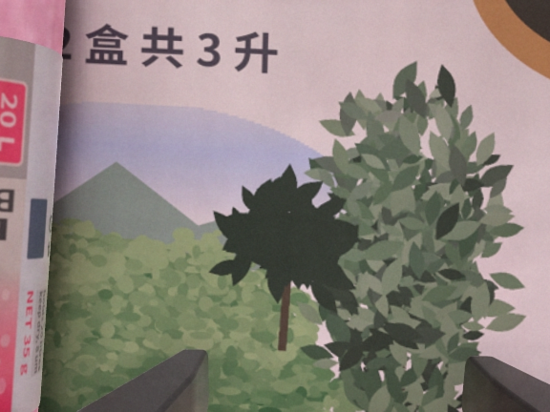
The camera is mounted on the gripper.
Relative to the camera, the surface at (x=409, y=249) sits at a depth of 6in.
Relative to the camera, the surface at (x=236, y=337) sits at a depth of 6in.
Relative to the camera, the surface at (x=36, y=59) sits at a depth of 5in.
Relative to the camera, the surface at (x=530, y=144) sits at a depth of 6in.
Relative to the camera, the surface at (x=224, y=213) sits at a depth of 6in.
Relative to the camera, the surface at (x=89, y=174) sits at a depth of 6in.
